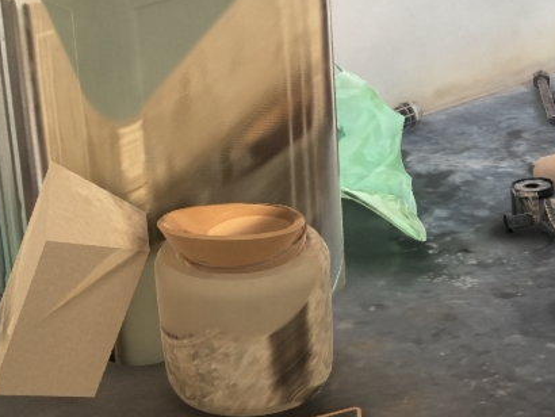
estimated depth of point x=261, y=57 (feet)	5.4
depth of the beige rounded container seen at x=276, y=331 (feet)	5.1
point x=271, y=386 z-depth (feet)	5.1
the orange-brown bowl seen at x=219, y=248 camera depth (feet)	5.0
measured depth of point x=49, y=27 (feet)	5.3
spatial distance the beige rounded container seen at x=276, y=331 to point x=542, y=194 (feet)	1.4
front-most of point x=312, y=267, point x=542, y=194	point x=312, y=267
